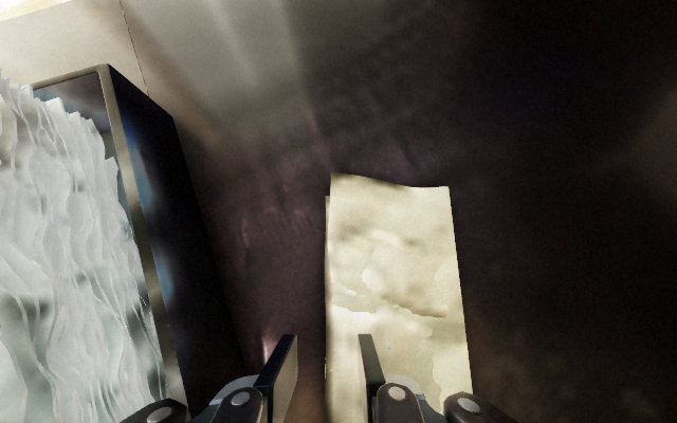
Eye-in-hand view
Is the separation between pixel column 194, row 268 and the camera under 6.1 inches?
Yes

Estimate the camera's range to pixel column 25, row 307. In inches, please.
2.5 inches

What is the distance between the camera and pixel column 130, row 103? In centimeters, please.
11.5 centimeters

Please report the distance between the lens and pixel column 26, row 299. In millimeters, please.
64 millimeters

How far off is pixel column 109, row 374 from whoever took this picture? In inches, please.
2.9 inches

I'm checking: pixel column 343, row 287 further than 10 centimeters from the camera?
Yes

